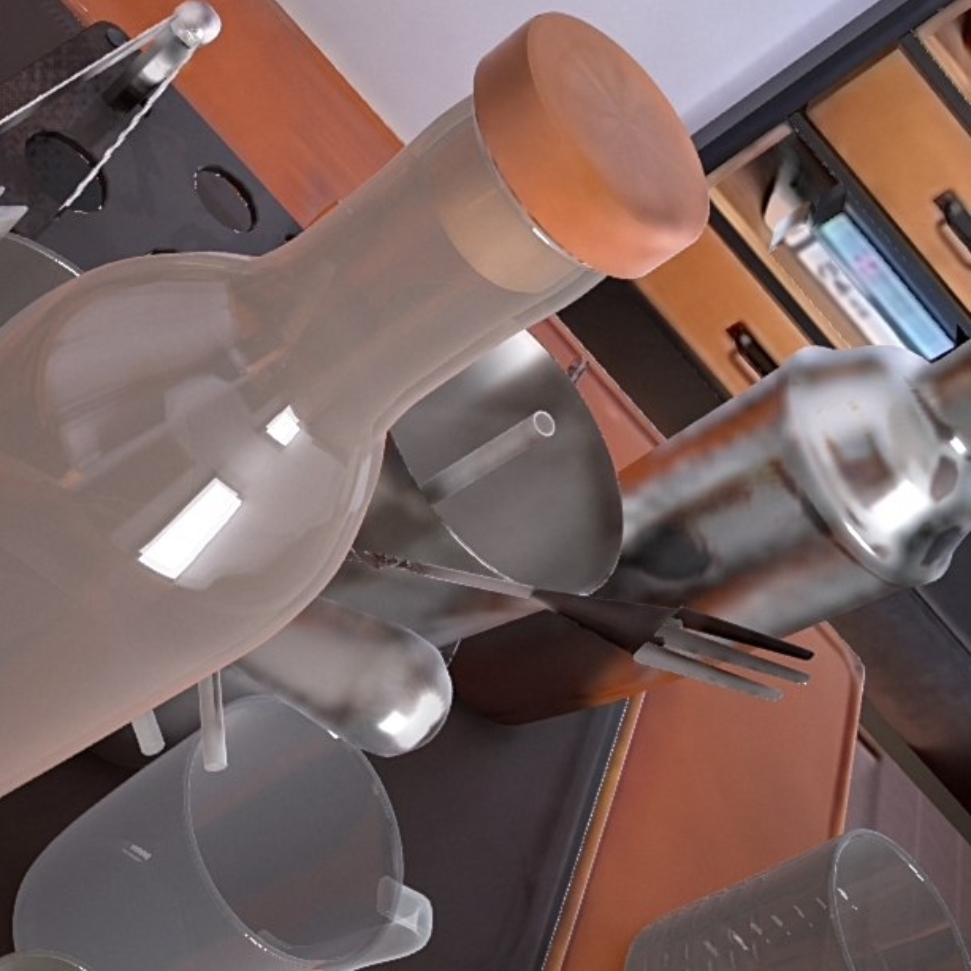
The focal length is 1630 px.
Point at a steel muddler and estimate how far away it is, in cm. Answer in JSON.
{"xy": [401, 686], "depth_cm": 30.6}
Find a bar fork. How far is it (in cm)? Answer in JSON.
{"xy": [613, 624], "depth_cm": 31.2}
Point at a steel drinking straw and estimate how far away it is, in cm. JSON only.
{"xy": [499, 453], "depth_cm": 36.8}
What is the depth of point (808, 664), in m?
0.82
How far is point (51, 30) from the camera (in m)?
0.66
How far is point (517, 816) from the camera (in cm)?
61.1
